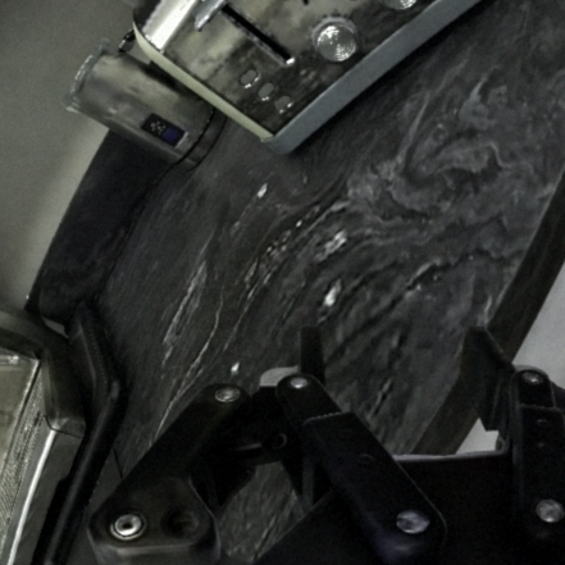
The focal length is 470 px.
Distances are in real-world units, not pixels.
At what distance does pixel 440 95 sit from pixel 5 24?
23.50 inches

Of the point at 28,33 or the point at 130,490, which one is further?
the point at 28,33

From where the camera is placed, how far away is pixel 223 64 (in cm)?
30.9

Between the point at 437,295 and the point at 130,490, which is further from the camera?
the point at 437,295

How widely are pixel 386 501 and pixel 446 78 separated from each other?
28.0cm

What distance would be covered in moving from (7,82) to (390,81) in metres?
0.535

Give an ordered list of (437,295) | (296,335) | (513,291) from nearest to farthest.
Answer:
(513,291)
(437,295)
(296,335)

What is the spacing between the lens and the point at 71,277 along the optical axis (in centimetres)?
66.6

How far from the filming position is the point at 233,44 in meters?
0.297

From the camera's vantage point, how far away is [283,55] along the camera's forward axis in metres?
0.317

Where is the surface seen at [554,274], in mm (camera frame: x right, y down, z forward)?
(137, -5, 208)

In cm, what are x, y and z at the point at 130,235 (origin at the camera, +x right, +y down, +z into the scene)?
(-22.9, -7.2, 67.2)

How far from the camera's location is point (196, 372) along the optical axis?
0.367 metres

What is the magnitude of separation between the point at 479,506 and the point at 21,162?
694 millimetres

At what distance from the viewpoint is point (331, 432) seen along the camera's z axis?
91 mm

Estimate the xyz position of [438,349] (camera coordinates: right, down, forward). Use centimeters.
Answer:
(7.2, 3.1, 20.6)

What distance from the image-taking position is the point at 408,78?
30.5 centimetres

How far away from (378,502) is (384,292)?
18.2cm

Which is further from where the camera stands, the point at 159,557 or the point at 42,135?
the point at 42,135

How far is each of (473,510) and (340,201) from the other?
25.4cm

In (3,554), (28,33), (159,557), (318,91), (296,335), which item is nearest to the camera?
(159,557)

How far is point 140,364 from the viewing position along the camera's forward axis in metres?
0.463

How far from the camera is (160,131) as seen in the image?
1.692 ft
